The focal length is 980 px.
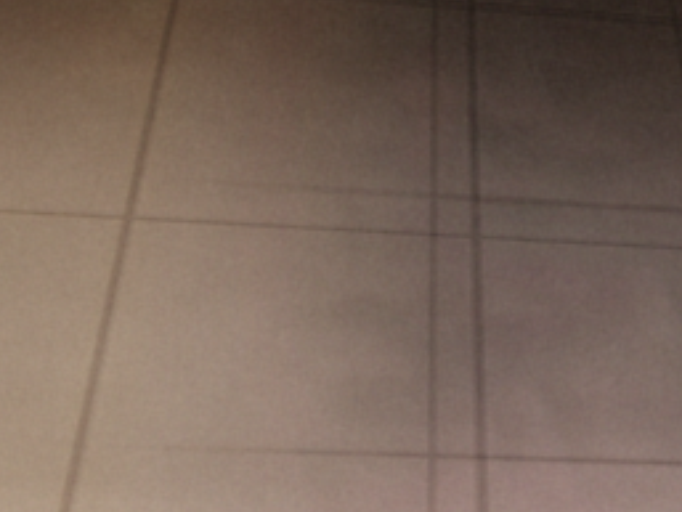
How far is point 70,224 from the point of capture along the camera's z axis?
86.6 cm

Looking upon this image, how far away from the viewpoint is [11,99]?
942mm

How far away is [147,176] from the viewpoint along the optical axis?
89.5 cm

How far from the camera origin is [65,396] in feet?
2.549

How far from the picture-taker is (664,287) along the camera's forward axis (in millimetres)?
833

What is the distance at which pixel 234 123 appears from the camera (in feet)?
3.053

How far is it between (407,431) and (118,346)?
23.8 centimetres

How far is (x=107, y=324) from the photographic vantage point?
2.662ft

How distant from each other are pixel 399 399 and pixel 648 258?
0.265 meters

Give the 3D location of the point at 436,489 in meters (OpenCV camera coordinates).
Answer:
(0.073, 0.177, 0.733)

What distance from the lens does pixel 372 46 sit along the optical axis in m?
0.989

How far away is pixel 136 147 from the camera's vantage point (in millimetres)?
913

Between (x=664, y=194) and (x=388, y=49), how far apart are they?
31.1cm

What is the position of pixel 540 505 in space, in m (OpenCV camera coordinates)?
(0.151, 0.189, 0.725)

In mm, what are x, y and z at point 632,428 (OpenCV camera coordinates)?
(234, 139, 759)

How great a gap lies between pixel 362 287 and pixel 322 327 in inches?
1.99
